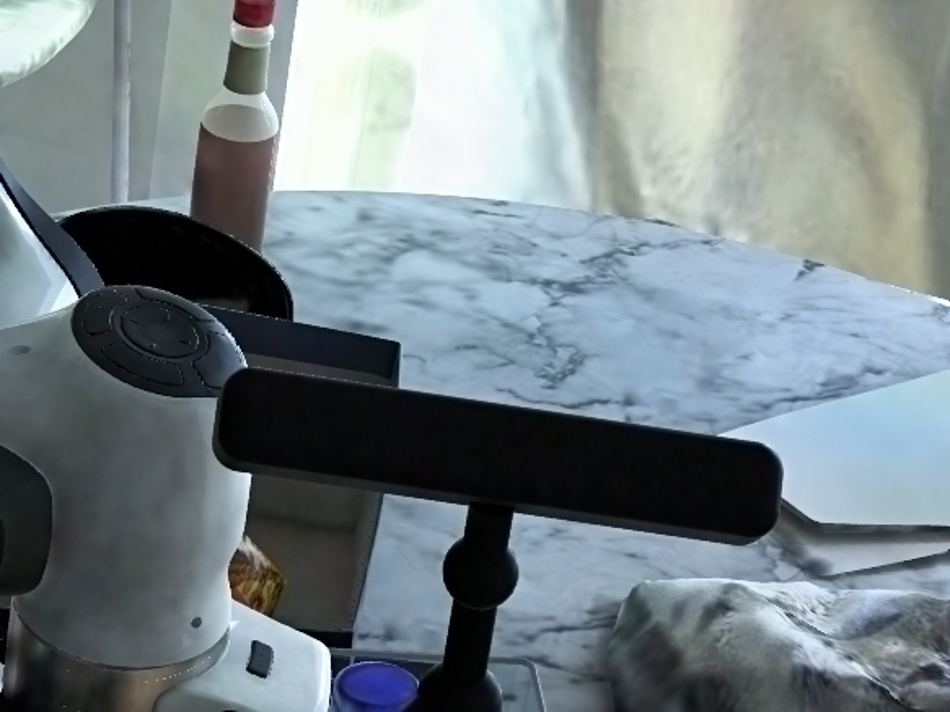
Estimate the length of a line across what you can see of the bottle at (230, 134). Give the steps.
True size ≈ 4.5 cm
Edges: (199, 130), (277, 140)
Apparent size = √((277 − 199)² + (140 − 130)²) = 79 px
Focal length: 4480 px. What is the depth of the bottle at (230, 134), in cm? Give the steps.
Distance = focal length × true size ÷ apparent size = 4480 × 4.5 ÷ 79 = 255.2 cm
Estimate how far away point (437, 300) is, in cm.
261.7
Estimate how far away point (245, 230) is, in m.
2.594
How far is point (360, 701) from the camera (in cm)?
201.6
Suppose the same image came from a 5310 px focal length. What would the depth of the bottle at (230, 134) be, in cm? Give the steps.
Distance = focal length × true size ÷ apparent size = 5310 × 4.5 ÷ 79 = 302.5 cm
